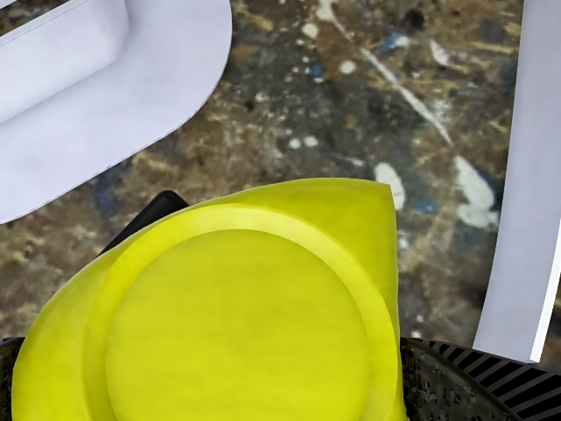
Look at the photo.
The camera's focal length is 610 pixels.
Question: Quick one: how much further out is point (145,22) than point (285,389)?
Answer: ~160 mm

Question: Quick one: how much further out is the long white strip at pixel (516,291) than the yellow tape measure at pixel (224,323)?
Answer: ~113 mm

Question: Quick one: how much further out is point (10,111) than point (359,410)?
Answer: ~139 mm

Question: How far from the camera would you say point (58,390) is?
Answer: ~103 mm

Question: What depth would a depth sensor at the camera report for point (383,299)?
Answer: ~112 mm

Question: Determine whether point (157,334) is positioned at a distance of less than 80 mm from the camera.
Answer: no

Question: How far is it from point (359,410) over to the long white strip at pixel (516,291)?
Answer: ~134 mm

